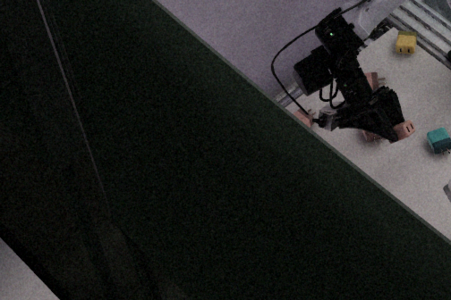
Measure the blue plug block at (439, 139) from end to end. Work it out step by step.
True span ~ 4.9 cm
Edge pixels: (434, 130), (445, 151)
Apparent span = sqrt((445 - 434)**2 + (151 - 130)**2) = 24 px
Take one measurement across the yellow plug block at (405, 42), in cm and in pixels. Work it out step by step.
True span ~ 5.0 cm
Edge pixels: (404, 53), (407, 31)
Apparent span = sqrt((407 - 404)**2 + (53 - 31)**2) = 22 px
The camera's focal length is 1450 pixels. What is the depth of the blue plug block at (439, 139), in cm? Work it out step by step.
Depth = focal length * true span / apparent span = 1450 * 4.9 / 24 = 296.0 cm
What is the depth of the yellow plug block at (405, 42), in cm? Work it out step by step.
Depth = focal length * true span / apparent span = 1450 * 5.0 / 22 = 329.5 cm
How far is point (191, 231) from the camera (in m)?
2.663
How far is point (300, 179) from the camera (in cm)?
204.1
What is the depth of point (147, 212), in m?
2.819
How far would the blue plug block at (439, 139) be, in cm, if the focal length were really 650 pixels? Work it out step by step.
Depth = focal length * true span / apparent span = 650 * 4.9 / 24 = 132.7 cm
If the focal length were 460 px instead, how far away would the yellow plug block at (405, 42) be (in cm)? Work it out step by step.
Depth = focal length * true span / apparent span = 460 * 5.0 / 22 = 104.5 cm
